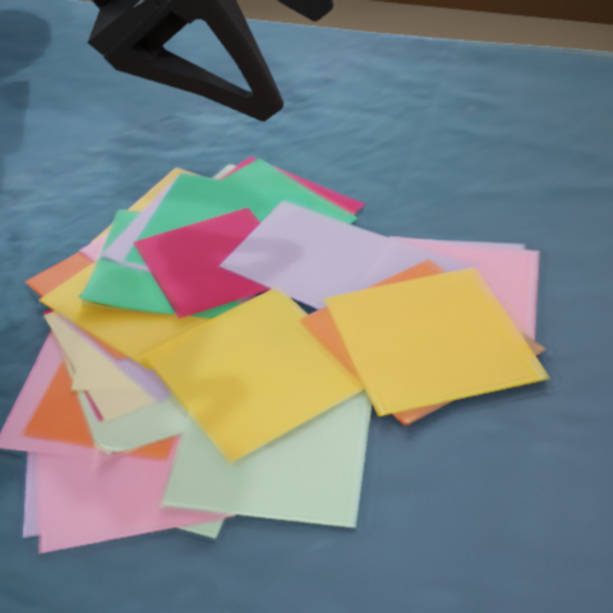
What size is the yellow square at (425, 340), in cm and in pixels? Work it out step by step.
True span ≈ 8.7 cm
Opposite edges: (350, 357), (513, 322)
Span in the image = √((513 - 350)² + (357 - 322)²) = 167 px
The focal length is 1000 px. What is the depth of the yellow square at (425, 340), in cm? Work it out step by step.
Depth = focal length × true span / span in the image = 1000 × 8.7 / 167 = 52.1 cm
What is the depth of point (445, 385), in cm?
47.9
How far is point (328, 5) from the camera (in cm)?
53.9
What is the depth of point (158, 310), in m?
0.53
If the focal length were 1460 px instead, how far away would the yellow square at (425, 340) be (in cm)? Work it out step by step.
Depth = focal length × true span / span in the image = 1460 × 8.7 / 167 = 76.1 cm
